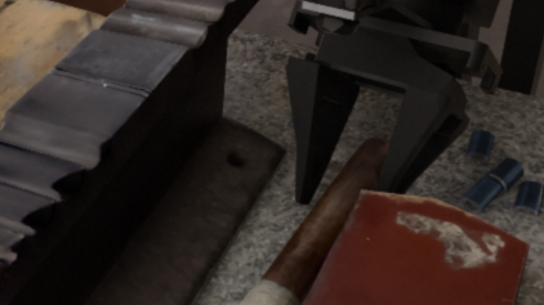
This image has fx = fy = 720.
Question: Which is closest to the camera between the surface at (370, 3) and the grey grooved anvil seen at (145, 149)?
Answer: the surface at (370, 3)

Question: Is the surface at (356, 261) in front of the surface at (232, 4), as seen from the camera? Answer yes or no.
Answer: yes

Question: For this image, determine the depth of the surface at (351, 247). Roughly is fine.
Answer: 0.31 metres

